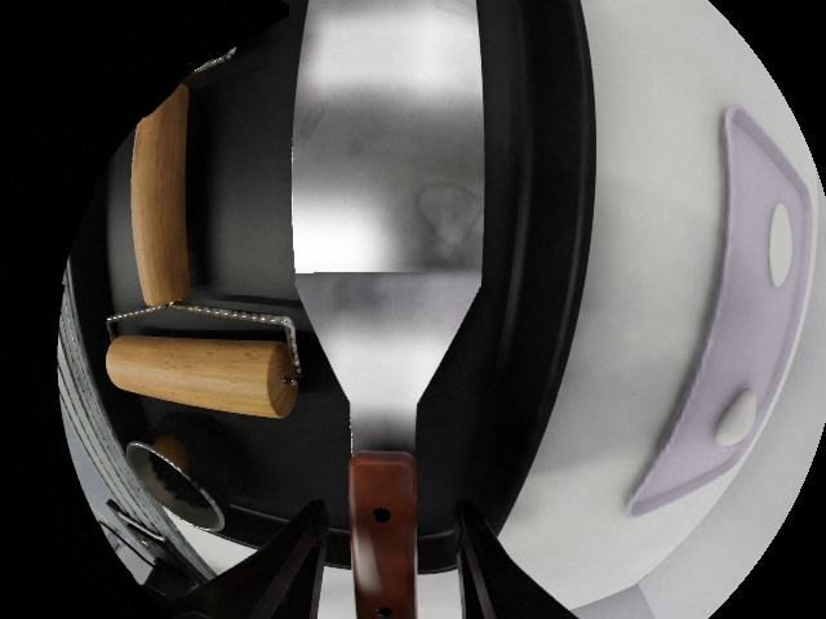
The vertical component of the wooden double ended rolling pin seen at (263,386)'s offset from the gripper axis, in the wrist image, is 4.5 cm up.
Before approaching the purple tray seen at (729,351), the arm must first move 22.9 cm to the right and 3.3 cm up.
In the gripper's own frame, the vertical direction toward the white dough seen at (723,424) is down.
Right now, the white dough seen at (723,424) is 25.9 cm from the gripper tips.
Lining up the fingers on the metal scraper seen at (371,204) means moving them 0.6 cm to the left and 10.2 cm up.
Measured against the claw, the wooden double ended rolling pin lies left.
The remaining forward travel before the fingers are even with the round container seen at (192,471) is 1.2 cm.
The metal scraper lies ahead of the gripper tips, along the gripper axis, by 3.9 cm.
